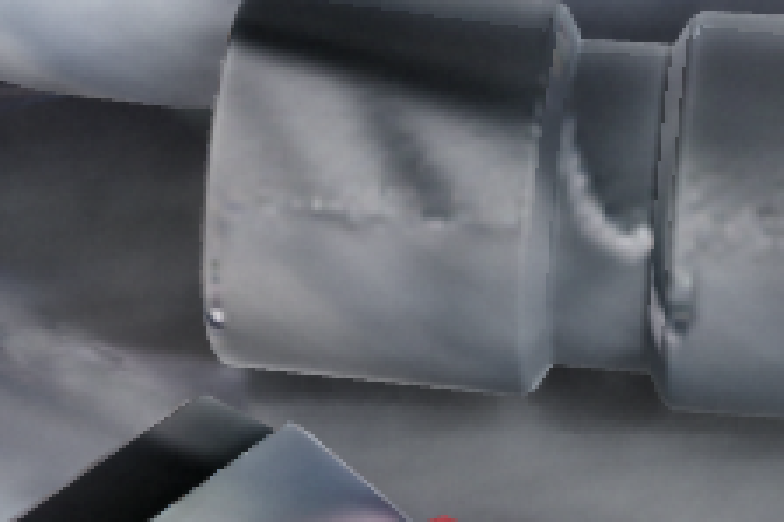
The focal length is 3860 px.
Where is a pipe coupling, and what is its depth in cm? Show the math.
Location: (477, 155)
Edge pixels: (490, 391), (518, 0)
Span in pixels = √((518 - 490)² + (391 - 0)²) = 392 px
Physical span ≈ 3.9 cm
Depth = focal length × physical span / span in pixels = 3860 × 3.9 / 392 = 38.4 cm
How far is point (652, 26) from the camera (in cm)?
40.8
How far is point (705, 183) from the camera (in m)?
0.366
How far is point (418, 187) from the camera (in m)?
0.372
